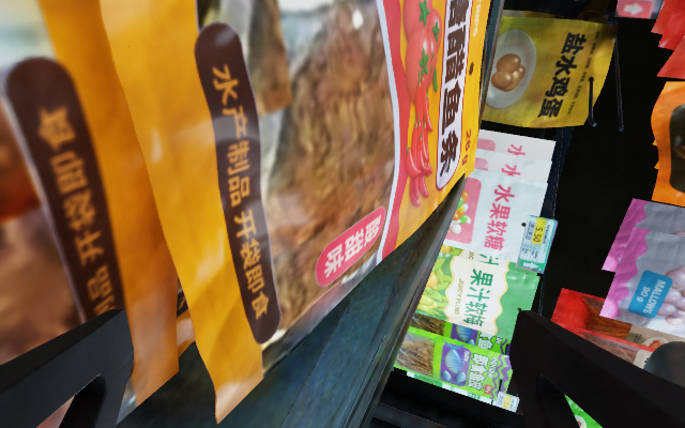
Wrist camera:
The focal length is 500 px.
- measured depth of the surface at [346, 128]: 16.8cm
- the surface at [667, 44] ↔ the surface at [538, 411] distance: 59.4cm
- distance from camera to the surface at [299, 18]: 14.0cm
